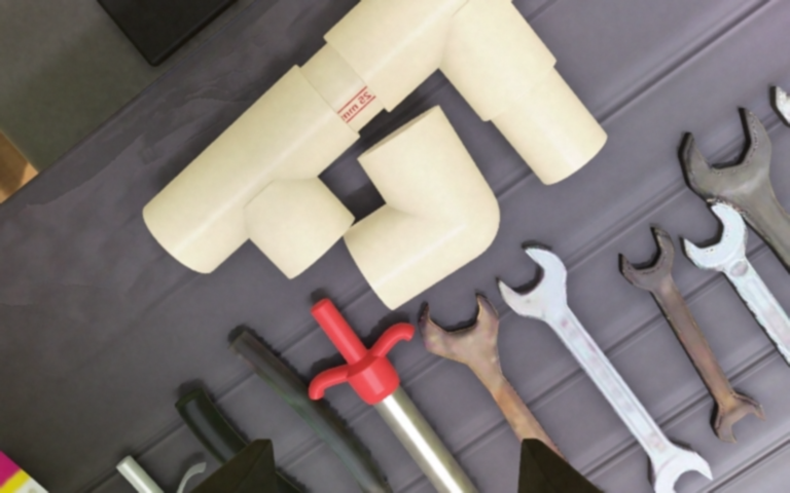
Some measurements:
(1) How far sideways must you move the gripper to be aligned with the cream elbow fitting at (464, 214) in centimetres? Number only. Positive means right.
Solution: 2.5
(2) side-to-side offset of the cream pipe assembly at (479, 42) from fingertips
(in centimetres) Number only. Count right as positive.
Solution: 2.9
(3) Is the gripper going to be short of the dark handled pliers at (273, 377) even after moving 30 cm in the direction it points? Return a boolean.
Solution: False
(4) L/R offset to the medium rusty brown spanner at (453, 345) from the tips in centimetres? Number only. Positive means right.
Solution: 2.4
(5) Tell me whether the small silver spanner at (713, 258) sits left of the fingers. Return a boolean.
Solution: False
(6) Tell me the sideways distance I'd have to cover to line up with the medium silver spanner at (679, 458). (in centimetres) Number only. Count right as positive.
Solution: 13.4
(7) From where the fingers are now, what move reaches point (517, 81)? Give all three directions. (in centimetres) Number only. Positive means right and down and forward.
Solution: (4.3, -4.7, 14.8)
